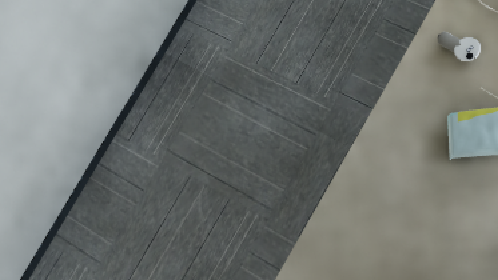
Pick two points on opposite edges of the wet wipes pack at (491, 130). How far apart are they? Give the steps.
True size ≈ 11.1 cm
Edge pixels: (490, 108), (493, 154)
Apparent size = √((493 - 490)² + (154 - 108)²) = 46 px
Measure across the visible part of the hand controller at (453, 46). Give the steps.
True size ≈ 10.5 cm
Edge pixels: (439, 43), (479, 52)
Apparent size = √((479 - 439)² + (52 - 43)²) = 41 px
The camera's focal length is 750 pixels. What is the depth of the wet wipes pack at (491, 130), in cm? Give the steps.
Depth = focal length · true size / apparent size = 750 · 11.1 / 46 = 181.0 cm
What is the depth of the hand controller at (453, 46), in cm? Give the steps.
Depth = focal length · true size / apparent size = 750 · 10.5 / 41 = 192.1 cm
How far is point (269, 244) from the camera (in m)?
2.714
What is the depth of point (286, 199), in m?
2.737
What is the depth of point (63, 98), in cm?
261.6
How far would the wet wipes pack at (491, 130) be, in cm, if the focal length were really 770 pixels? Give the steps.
Depth = focal length · true size / apparent size = 770 · 11.1 / 46 = 185.8 cm
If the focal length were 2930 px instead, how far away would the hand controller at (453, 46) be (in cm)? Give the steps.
Depth = focal length · true size / apparent size = 2930 · 10.5 / 41 = 750.4 cm
